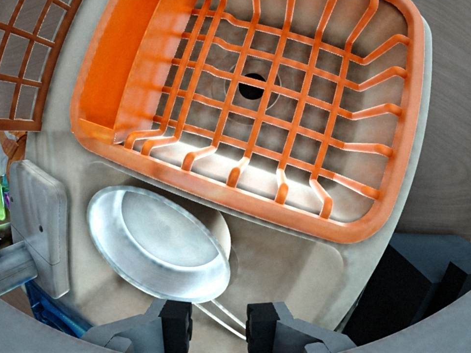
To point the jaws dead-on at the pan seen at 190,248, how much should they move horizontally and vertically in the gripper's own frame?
left: 0.9 in; up: 0.5 in
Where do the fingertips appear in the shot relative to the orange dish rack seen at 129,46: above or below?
below
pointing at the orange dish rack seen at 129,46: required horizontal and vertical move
left: 2.1 in; up: 5.4 in
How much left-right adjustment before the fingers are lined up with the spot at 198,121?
left: 0.6 in
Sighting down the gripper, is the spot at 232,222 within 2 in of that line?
yes
